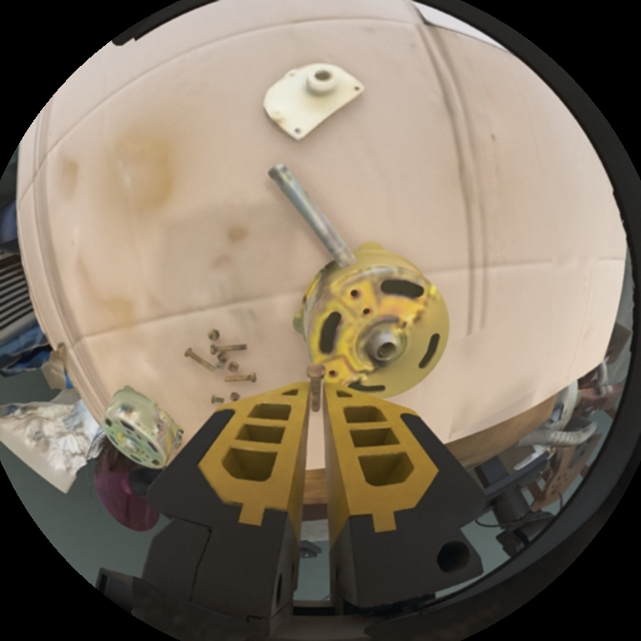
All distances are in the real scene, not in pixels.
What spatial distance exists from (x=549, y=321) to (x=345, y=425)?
0.748 ft

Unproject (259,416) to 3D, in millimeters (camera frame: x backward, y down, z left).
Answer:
(-69, 30, 19)

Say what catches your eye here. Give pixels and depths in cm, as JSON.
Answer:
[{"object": "gold motor housing", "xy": [359, 349], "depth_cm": 11.3}, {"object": "cream gearbox cover plate", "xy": [316, 88], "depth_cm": 8.2}]

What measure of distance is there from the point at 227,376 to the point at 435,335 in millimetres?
136

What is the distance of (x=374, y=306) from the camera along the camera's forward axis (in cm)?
10.7

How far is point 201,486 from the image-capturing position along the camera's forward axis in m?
0.032

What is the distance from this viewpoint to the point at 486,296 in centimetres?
14.1

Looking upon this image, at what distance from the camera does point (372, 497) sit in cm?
3.3

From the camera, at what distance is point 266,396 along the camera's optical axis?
7.3cm

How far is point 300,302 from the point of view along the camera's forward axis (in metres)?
0.138

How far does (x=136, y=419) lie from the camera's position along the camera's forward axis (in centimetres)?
14.4

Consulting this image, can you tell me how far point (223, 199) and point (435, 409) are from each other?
21.6cm

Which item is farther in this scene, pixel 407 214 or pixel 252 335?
pixel 252 335

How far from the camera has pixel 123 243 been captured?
117 mm

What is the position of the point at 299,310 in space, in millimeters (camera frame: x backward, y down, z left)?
(-140, -6, 12)

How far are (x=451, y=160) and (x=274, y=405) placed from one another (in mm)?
156

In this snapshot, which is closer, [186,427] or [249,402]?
[249,402]

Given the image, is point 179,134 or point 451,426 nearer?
point 179,134
